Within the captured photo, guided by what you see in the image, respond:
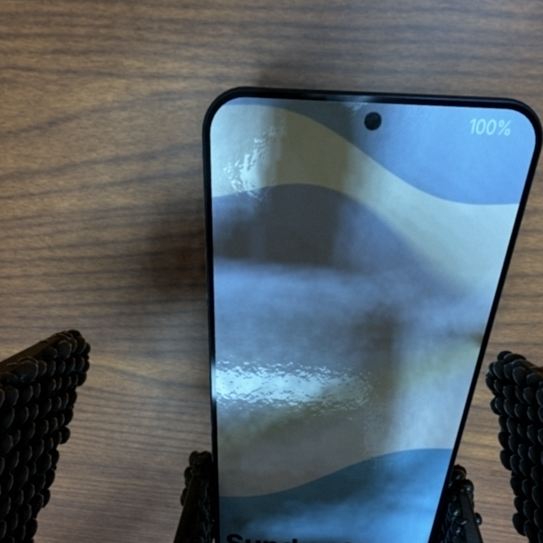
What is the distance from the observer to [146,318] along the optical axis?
0.646 feet

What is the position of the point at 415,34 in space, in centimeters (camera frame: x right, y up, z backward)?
(4.9, 8.1, -14.4)

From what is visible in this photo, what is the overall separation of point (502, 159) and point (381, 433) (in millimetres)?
81

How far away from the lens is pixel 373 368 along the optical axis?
0.116 m

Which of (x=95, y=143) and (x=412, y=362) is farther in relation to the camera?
(x=95, y=143)

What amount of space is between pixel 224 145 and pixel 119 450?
199mm

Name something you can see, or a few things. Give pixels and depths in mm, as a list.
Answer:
- phone (349, 304): 109 mm

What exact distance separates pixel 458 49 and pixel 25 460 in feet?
0.557

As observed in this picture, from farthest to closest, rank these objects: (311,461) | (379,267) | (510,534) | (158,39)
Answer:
(510,534), (158,39), (311,461), (379,267)

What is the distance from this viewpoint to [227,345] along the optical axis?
0.116 meters

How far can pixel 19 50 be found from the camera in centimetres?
15.7

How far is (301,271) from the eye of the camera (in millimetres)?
106

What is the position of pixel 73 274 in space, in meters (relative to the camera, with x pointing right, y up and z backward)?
(-0.089, -0.002, -0.191)

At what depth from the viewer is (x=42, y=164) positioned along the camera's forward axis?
173 mm

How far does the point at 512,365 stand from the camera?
0.095 metres

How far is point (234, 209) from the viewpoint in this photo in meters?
0.101

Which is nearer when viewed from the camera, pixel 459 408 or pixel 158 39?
pixel 459 408

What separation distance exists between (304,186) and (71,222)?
0.409ft
